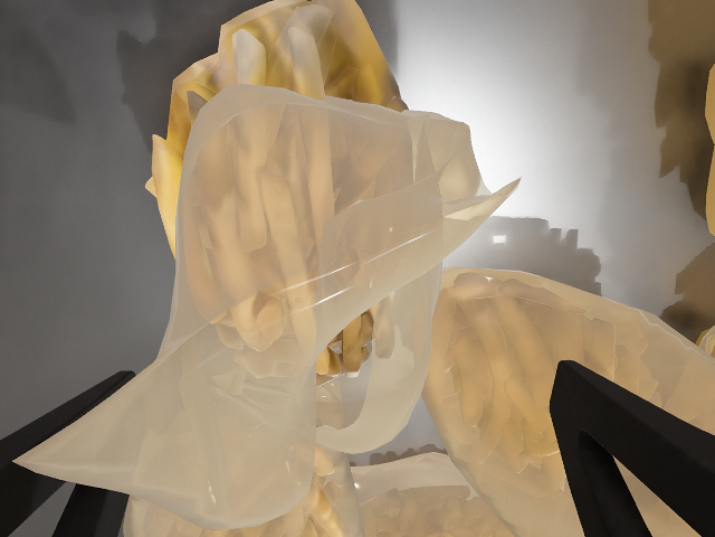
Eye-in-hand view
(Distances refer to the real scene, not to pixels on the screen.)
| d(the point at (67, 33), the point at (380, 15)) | 0.082 m |
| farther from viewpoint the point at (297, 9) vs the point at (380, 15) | the point at (380, 15) |
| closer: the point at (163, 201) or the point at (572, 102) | the point at (163, 201) |
